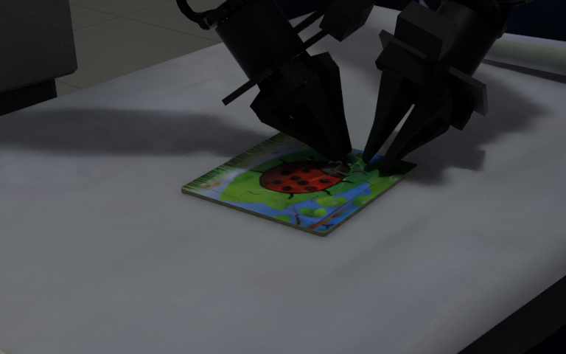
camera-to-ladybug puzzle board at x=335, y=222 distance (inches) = 32.5
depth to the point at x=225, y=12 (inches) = 34.8
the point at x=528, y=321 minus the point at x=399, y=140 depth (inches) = -6.3
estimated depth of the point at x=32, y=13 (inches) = 45.5
